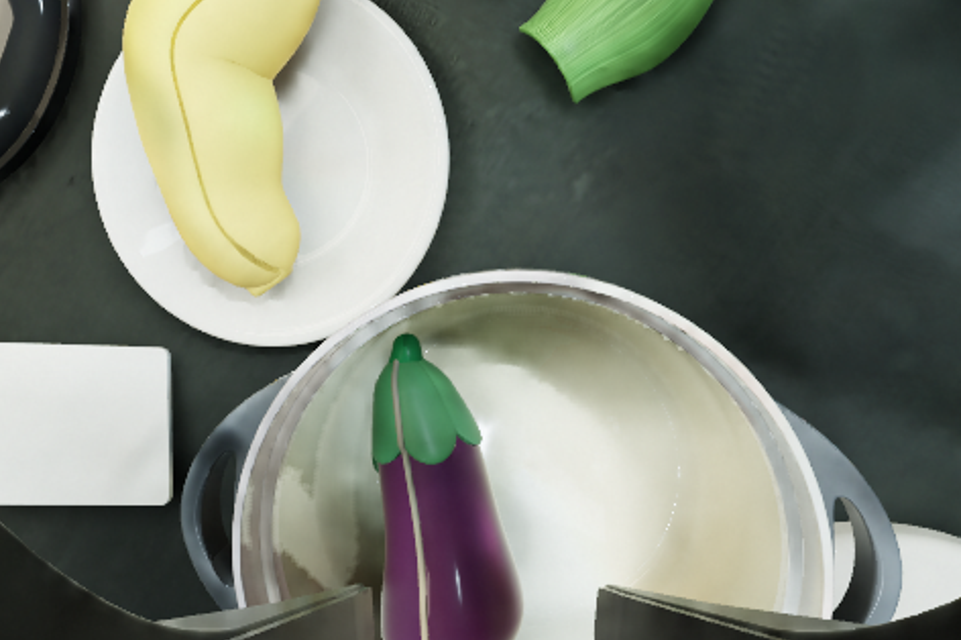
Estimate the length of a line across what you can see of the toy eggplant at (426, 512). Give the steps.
Real size ≈ 2.9 cm
Endpoints: (383, 515), (498, 508)
Size in the image = sqrt((498 - 383)^2 + (515 - 508)^2) = 115 px
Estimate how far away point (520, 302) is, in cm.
17.0
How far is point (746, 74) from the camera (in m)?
0.17
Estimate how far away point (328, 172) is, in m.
0.18
